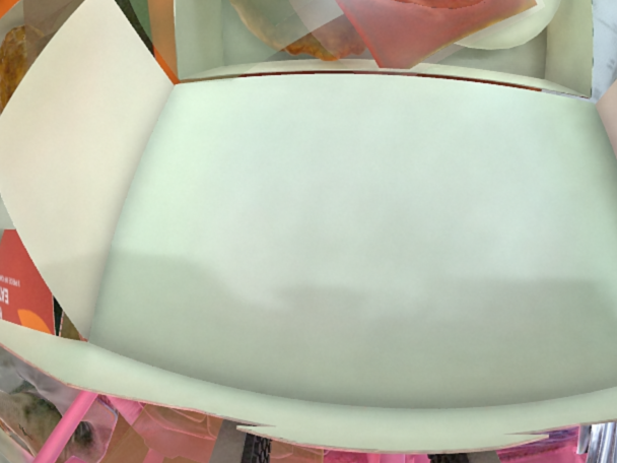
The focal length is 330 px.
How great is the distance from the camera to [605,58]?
4.35 inches

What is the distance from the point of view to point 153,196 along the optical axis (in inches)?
4.02

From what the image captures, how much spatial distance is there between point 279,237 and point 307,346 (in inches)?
1.20

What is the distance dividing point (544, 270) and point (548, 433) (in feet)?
1.142

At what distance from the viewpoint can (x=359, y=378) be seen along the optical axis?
2.88 inches

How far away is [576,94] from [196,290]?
156 mm

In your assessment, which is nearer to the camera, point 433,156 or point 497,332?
point 497,332

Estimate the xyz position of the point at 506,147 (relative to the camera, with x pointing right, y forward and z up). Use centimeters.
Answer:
(6.4, 8.9, 2.6)

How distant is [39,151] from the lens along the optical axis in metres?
0.069

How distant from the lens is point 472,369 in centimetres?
6.9

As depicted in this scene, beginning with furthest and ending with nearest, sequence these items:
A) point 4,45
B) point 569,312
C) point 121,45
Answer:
point 4,45 → point 121,45 → point 569,312

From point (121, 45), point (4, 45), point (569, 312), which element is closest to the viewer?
point (569, 312)

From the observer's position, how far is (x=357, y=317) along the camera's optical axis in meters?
0.079

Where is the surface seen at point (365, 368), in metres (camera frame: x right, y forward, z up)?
(0.013, 0.074, -0.033)

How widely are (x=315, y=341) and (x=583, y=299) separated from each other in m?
0.076

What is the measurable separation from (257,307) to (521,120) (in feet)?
0.343

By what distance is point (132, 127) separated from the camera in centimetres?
10.4

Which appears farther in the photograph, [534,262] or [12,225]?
[12,225]

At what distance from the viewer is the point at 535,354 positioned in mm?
67

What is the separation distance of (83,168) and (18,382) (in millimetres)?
340

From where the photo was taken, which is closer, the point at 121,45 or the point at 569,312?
the point at 569,312

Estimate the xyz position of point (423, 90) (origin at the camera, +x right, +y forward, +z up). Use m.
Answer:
(0.040, 0.102, 0.049)

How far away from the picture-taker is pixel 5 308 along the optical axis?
0.116 meters
